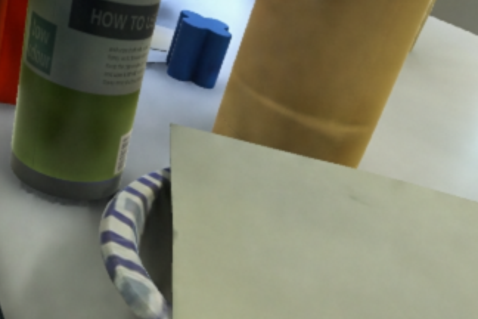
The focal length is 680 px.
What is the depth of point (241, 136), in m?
0.381
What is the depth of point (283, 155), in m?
0.332
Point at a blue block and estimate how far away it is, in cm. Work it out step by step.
Position in the image: (207, 53)
Opposite edges: (188, 81), (208, 18)
Span in pixels = √((208 - 188)² + (81 - 18)²) = 66 px
Actual span ≈ 4.6 cm
Depth = focal length × actual span / span in pixels = 680 × 4.6 / 66 = 47.4 cm
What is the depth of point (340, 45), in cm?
34.5
